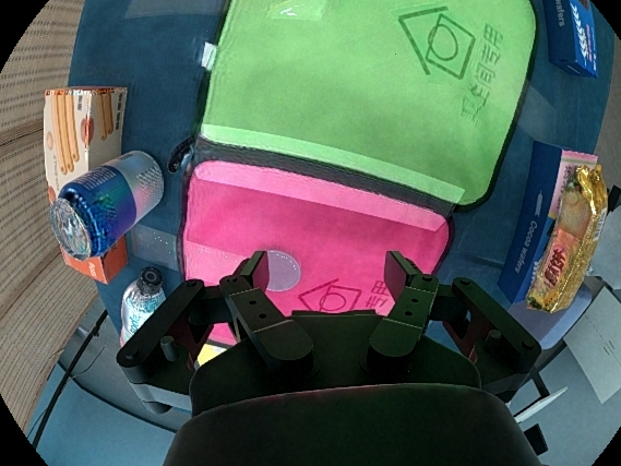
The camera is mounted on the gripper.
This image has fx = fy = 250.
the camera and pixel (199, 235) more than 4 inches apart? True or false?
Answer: True
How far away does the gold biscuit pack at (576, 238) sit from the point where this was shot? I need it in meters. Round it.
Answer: 0.15 meters.
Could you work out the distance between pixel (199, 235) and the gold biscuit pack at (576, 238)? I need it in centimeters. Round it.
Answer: Close to 40 centimeters.
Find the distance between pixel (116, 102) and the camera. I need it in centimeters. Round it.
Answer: About 16 centimeters.
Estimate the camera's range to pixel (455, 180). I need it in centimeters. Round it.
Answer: 21 centimeters or so.
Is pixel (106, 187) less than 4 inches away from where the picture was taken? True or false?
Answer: False
